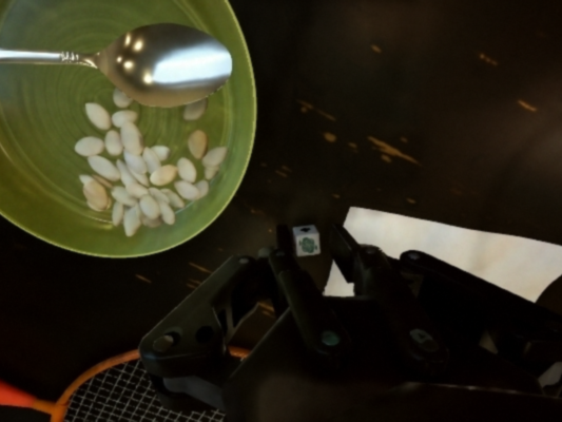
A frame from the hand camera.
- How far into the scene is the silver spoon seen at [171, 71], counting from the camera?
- 140 mm.
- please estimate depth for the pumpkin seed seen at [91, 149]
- 152 mm.
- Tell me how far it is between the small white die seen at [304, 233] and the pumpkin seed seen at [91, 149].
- 148 mm.
